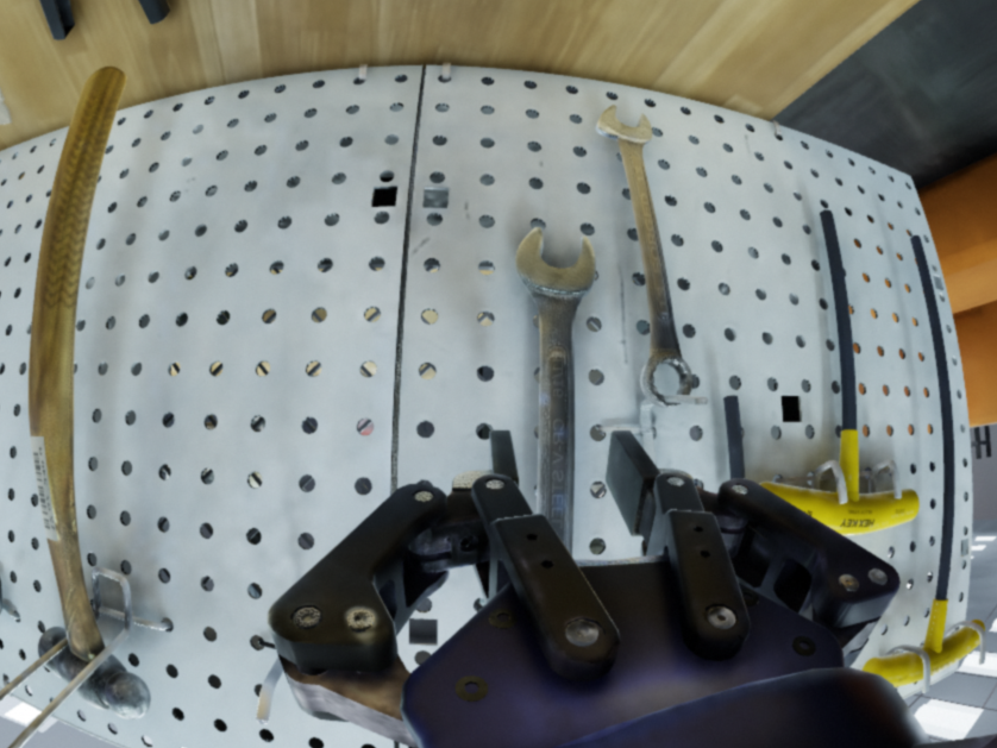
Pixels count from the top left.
What is the separation between the fingertips and the large wrench at [546, 287]? Give it in millimetres. Just the number.
=> 72
How far does the hand have to reach forward to get level with the small wrench at [653, 278]? Give it in millimetres. Just the number.
=> 45
How far across, left or right, is the small wrench at [653, 278] from the jaws? Give it in millimetres. Just the number. Use signs: + is right.
=> +46
How far apart sideways are the gripper tips and pixel [697, 272], and in what direction? Give it in millimetres. Just the number. Count right as positive.
=> +85
Looking at this photo, what's the depth of pixel [697, 272]? Give it in millimetres. Just the number.
=> 221
Please state the horizontal and vertical adjustment that aligns the gripper's axis with pixel [851, 475]. Give it in millimetres. Just the number. Use signs: + is right and down.
=> (+163, +25)
